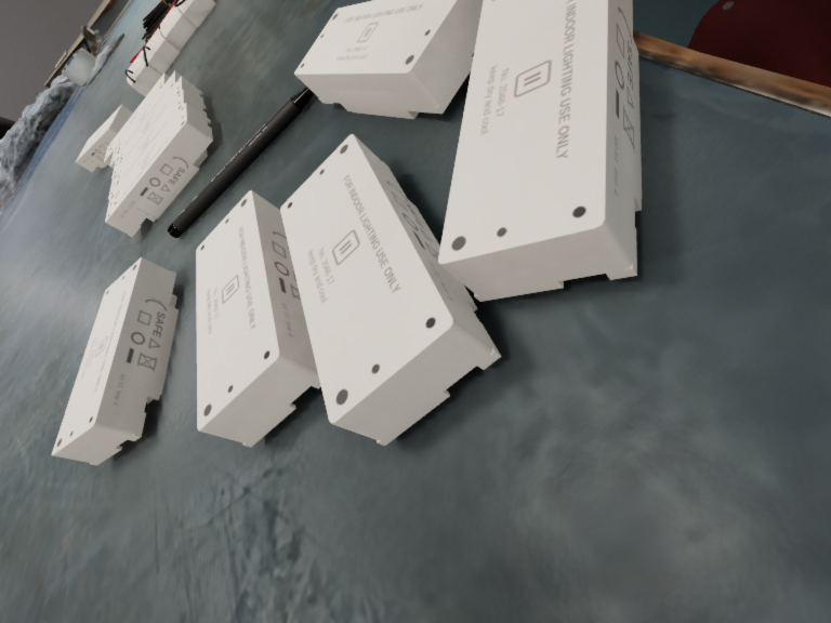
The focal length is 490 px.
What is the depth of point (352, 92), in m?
0.202
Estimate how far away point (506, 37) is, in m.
0.130
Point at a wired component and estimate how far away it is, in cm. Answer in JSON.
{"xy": [162, 53], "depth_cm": 58.8}
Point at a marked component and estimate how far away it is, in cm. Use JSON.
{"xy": [174, 77], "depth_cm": 41.1}
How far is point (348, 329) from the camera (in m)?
0.119
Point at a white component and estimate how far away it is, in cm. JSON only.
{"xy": [93, 409], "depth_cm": 20.2}
